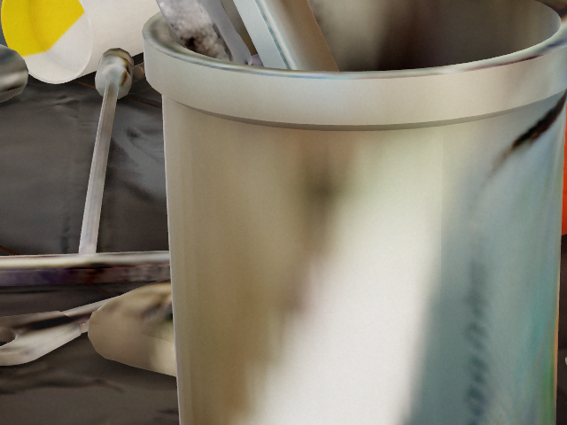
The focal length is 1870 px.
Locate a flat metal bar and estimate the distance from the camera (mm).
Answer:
[117,266], 667 mm

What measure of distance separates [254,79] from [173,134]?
0.138 ft

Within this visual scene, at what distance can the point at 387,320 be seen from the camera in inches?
16.99

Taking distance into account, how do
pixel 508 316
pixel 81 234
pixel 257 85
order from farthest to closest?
1. pixel 81 234
2. pixel 508 316
3. pixel 257 85

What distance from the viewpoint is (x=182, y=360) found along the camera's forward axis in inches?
18.58

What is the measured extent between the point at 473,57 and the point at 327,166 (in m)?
0.093

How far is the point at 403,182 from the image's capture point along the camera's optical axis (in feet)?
1.382

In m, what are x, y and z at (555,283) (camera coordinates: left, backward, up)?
(-0.067, -0.462, -0.018)

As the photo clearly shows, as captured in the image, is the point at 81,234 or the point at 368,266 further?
the point at 81,234

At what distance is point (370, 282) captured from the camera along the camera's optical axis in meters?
0.428

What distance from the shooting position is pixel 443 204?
42.5 cm

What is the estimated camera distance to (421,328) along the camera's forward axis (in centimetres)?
43.3

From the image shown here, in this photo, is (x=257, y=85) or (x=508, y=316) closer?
(x=257, y=85)

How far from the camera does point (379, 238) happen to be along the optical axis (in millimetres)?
425

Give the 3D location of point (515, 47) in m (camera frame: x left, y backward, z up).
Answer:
(-0.060, -0.486, 0.043)

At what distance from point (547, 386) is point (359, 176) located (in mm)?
84

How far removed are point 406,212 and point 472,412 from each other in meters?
0.055

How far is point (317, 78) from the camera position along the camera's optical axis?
41.1 cm
